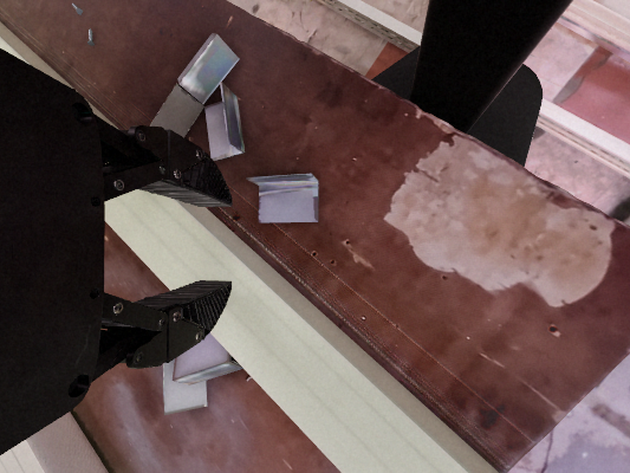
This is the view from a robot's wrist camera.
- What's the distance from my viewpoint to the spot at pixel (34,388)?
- About 5.3 centimetres.
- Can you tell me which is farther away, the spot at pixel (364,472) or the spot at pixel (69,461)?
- The spot at pixel (69,461).
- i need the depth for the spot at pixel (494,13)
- About 30.1 centimetres.
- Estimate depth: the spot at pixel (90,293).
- About 6.8 centimetres.
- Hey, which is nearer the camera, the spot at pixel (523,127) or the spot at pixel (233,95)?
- The spot at pixel (233,95).
